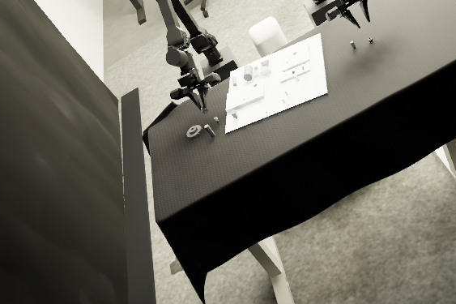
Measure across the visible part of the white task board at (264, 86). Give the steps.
Actual span ≈ 37.8 cm
Edge pixels: (226, 102), (323, 63)
Span in pixels = √((323 - 226)² + (102 - 63)²) = 105 px
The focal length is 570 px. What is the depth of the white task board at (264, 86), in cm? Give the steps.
Depth = focal length · actual span / span in pixels = 570 · 37.8 / 105 = 205.2 cm
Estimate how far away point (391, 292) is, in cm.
220.1
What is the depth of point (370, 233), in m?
2.44
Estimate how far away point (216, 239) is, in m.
1.89
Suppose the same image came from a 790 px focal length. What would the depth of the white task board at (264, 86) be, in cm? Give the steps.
Depth = focal length · actual span / span in pixels = 790 · 37.8 / 105 = 284.4 cm
